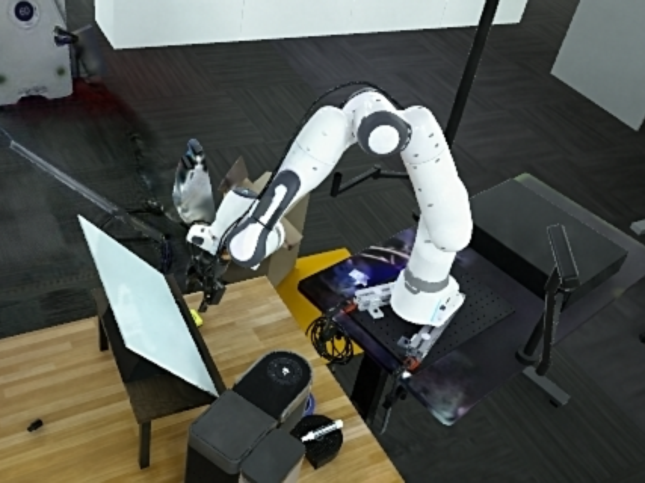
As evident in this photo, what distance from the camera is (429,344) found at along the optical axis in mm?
1920

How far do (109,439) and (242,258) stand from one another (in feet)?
1.671

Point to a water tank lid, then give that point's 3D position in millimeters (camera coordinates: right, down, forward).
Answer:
[268,456], at (-99, 392, 1298)

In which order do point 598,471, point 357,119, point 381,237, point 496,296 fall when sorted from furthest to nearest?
point 381,237 > point 598,471 > point 496,296 > point 357,119

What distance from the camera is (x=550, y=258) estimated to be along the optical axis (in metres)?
2.246

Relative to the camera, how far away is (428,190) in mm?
1709

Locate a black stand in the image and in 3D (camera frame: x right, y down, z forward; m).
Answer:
(165, 388), at (-0.333, 0.313, 1.509)

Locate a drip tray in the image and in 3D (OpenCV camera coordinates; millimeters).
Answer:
(328, 447), at (14, 481, 1667)

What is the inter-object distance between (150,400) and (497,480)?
1.591m

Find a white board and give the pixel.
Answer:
(139, 290)

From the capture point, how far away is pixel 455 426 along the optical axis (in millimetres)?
2756

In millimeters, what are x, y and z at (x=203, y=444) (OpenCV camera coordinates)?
(-217, 370, 1297)

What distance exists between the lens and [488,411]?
284.4 centimetres

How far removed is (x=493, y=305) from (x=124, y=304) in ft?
3.839

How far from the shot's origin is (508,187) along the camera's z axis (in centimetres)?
253.0

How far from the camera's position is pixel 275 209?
1625 millimetres

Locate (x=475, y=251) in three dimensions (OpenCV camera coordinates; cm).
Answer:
(50.3, 3.2, 236.2)

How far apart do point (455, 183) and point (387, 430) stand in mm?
1291

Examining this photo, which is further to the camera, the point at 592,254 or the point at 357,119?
the point at 592,254

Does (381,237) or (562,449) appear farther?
(381,237)

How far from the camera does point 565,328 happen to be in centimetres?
214.1

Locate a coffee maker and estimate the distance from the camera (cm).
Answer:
(265, 393), 140.6 cm
